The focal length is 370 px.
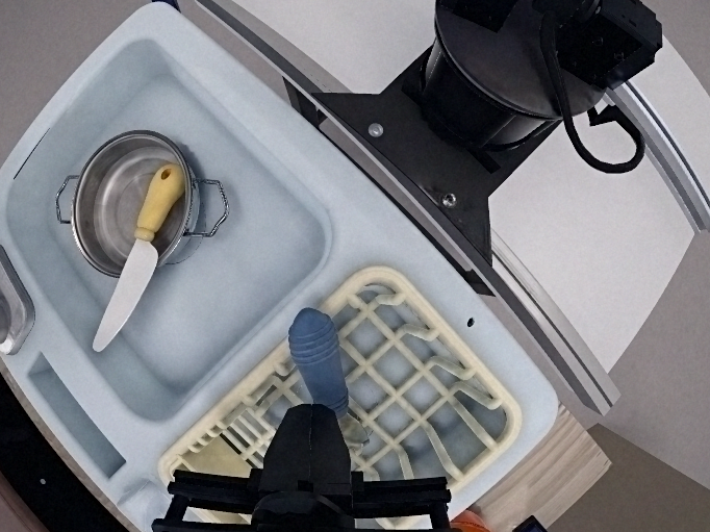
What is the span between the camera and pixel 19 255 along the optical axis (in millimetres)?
182

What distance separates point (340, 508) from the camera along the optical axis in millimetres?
100

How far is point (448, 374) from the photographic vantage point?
238 millimetres

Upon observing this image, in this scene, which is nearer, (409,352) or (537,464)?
(409,352)

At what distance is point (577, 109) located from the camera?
0.149 meters

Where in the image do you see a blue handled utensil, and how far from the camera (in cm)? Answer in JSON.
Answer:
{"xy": [318, 350], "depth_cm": 16.2}

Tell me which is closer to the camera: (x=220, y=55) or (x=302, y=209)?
(x=220, y=55)

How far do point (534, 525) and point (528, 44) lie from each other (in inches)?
14.81

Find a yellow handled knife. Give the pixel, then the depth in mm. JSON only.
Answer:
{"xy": [134, 278], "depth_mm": 204}

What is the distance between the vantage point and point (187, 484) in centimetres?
10.7

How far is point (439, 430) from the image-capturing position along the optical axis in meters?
0.238

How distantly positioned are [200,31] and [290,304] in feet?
0.584

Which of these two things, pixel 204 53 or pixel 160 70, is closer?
pixel 204 53

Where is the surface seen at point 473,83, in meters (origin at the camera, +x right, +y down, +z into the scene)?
(0.057, -0.088, 0.159)

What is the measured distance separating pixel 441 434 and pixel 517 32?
24.9 cm

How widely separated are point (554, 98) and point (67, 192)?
1.114 ft

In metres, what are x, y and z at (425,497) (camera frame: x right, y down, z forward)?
(0.025, 0.079, 0.109)

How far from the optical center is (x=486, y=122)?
0.192 m

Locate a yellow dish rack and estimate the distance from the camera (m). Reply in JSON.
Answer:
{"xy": [436, 325], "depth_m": 0.181}

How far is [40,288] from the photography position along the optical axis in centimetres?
18.3
